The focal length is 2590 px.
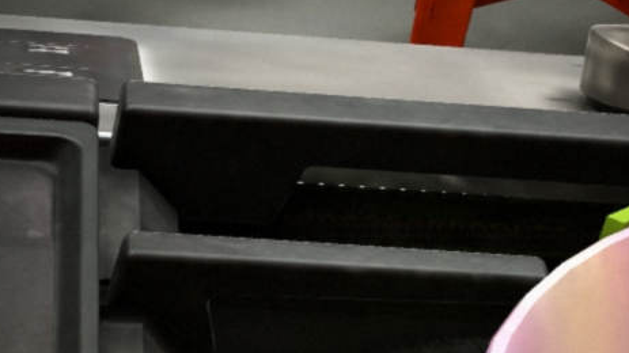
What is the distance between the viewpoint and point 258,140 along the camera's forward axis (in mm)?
548

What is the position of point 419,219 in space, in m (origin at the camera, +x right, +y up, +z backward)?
(0.023, -0.009, -0.572)

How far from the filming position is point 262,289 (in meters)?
0.498

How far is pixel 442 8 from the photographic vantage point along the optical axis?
2439 mm

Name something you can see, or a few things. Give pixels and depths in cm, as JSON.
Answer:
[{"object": "stove grate", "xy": [228, 150], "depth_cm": 54.9}]

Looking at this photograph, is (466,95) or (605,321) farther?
(466,95)

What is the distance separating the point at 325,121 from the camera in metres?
0.548

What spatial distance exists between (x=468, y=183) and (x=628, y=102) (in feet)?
0.248

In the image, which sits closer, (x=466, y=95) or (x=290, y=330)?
(x=290, y=330)

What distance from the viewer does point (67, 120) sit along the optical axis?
0.538m

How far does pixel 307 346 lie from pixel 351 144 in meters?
0.049

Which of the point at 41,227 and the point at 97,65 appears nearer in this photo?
the point at 41,227

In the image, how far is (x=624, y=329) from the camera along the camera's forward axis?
14.53 inches

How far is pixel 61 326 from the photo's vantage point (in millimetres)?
475

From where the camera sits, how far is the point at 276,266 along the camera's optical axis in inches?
19.53

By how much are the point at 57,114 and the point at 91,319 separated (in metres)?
0.077

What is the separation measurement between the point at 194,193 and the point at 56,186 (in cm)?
4.1

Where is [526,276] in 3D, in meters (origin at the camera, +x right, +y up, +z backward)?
(0.041, -0.019, -0.502)
